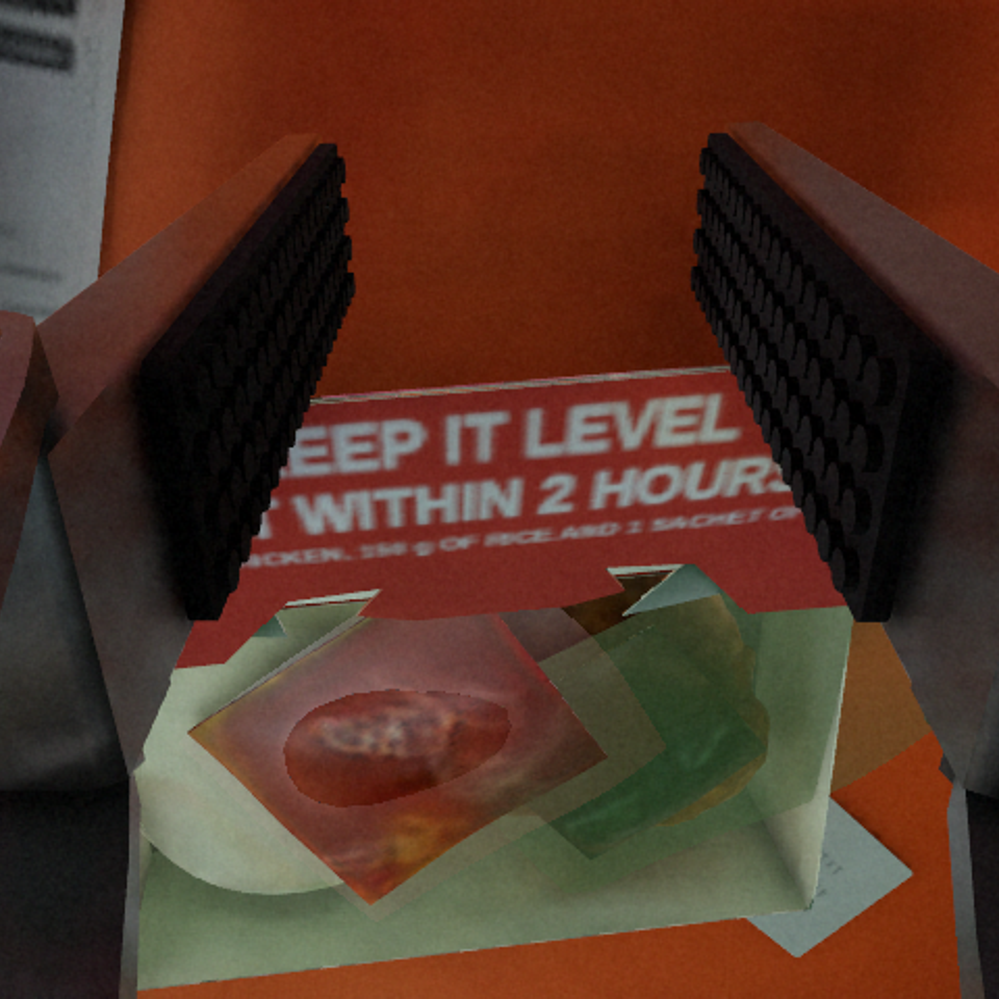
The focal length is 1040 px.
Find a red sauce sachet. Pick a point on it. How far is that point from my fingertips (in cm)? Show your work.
Where the fingertips would meet: at (520, 218), depth ≈ 13.2 cm
Red sauce sachet: at (431, 741), depth ≈ 23.6 cm
Forward = object depth − fingertip depth = 23.6 − 13.2 = 10.4 cm
Right of the fingertips ≈ -1.3 cm
Down from the fingertips ≈ 9.1 cm
Straight-line distance = √(forward² + right² + down²) = √(10.4² + (-1.3)² + 9.1²) = 13.9 cm
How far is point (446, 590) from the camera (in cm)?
14.3
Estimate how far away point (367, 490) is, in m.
0.123
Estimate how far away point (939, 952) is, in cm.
35.4
